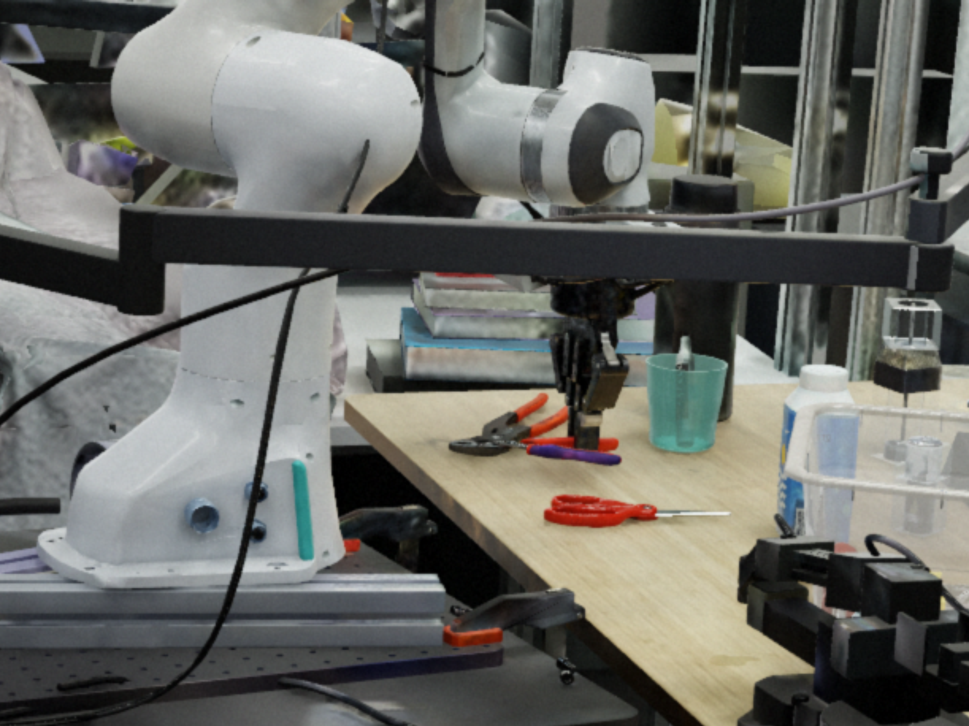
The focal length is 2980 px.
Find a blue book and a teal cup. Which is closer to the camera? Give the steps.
Blue book: at (513, 370), depth ~ 307.7 cm
Teal cup: at (689, 412), depth ~ 276.7 cm
Depths: 276.7 < 307.7
Closer to the camera: teal cup
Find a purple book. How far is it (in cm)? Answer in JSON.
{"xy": [459, 328], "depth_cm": 309.6}
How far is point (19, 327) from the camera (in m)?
2.955
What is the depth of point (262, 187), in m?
2.099
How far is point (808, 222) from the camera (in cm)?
333.1
